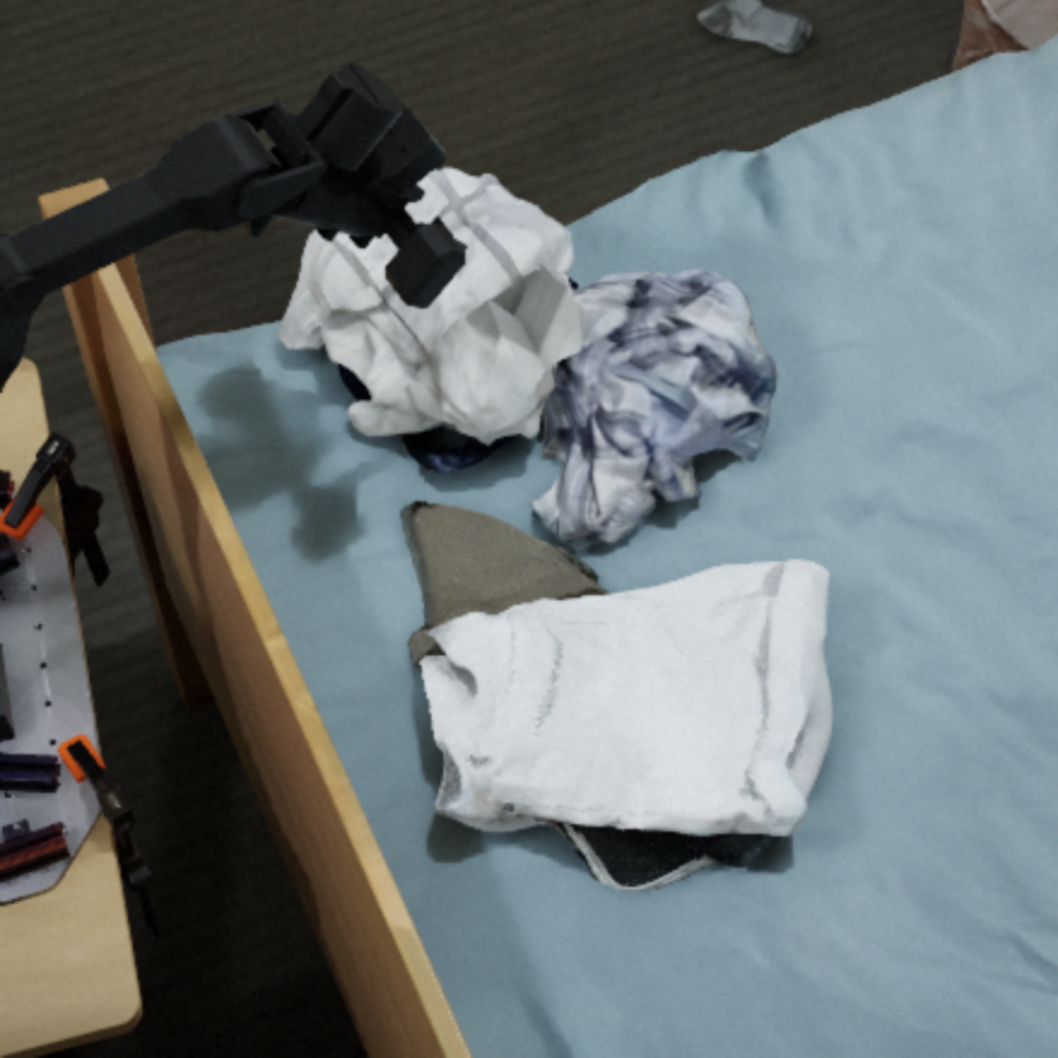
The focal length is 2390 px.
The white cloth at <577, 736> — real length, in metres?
0.35 metres
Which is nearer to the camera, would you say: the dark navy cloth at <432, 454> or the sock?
the dark navy cloth
